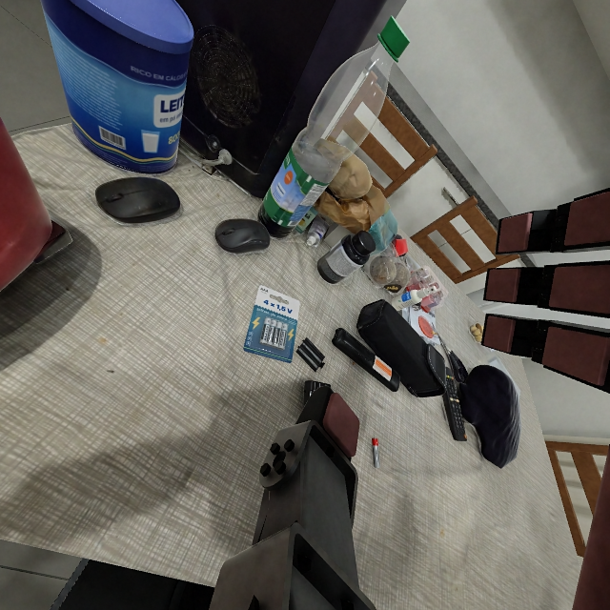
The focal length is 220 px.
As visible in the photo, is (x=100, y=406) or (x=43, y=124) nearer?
(x=100, y=406)

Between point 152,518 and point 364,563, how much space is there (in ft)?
0.985

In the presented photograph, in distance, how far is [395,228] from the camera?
56.5cm

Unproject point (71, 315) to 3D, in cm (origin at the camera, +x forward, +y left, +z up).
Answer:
(24.4, 26.0, -1.2)

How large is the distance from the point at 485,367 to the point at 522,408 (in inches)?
16.85

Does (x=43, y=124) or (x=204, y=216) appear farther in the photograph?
(x=43, y=124)

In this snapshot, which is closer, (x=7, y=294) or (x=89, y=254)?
(x=7, y=294)

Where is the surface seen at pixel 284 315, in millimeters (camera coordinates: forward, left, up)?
(396, 37, -20)

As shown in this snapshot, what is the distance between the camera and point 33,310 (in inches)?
9.09

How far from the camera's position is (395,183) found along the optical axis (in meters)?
1.098

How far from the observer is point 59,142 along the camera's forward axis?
0.983 ft

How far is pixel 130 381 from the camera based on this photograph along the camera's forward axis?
0.250m

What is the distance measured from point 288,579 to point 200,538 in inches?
11.42

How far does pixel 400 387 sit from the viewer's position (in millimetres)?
497

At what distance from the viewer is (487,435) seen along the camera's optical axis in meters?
0.562

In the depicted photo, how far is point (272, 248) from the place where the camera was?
0.441m

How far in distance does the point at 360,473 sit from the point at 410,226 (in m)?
1.484
